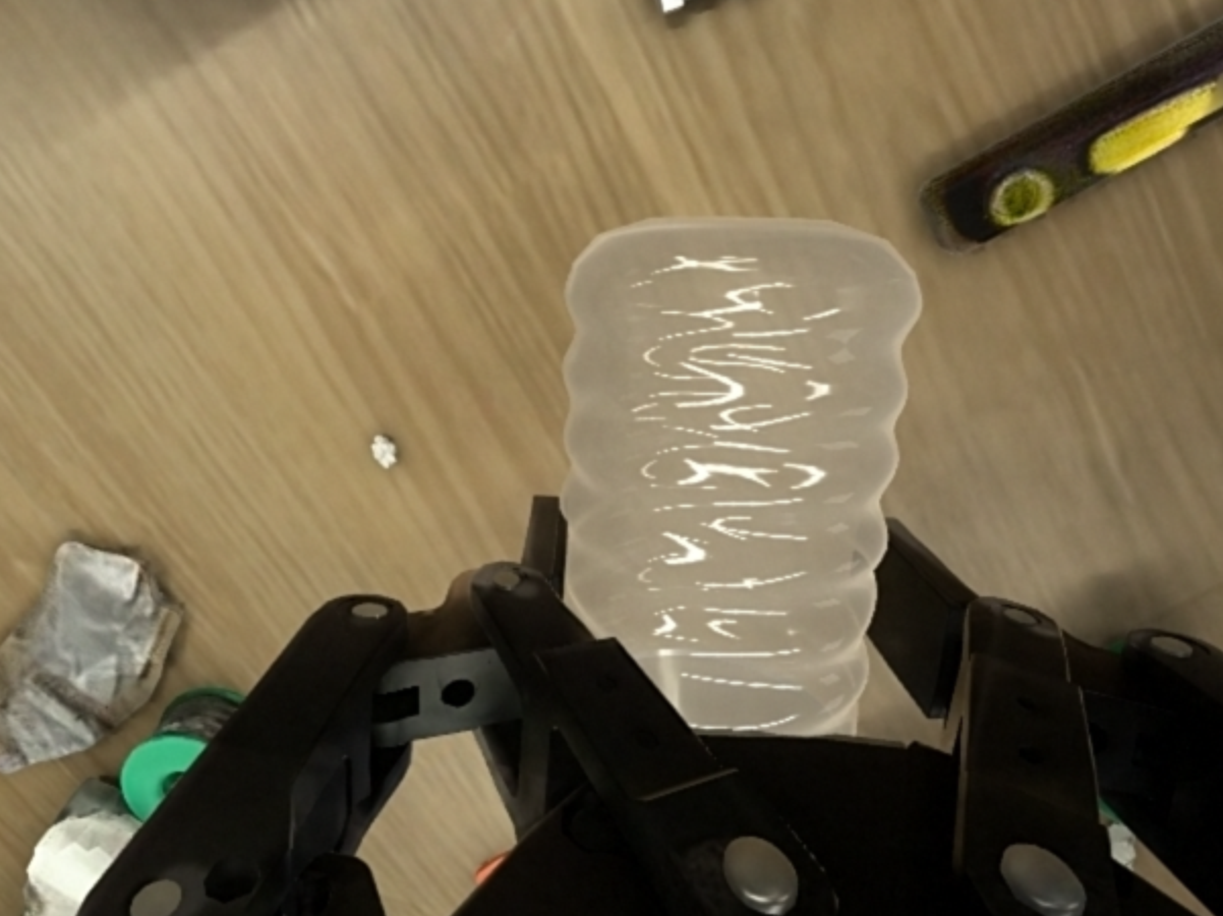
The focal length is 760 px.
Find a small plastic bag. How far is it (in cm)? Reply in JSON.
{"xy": [88, 607], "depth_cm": 29.1}
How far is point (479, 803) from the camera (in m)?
0.319
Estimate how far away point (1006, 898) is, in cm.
6.3
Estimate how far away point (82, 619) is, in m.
0.296
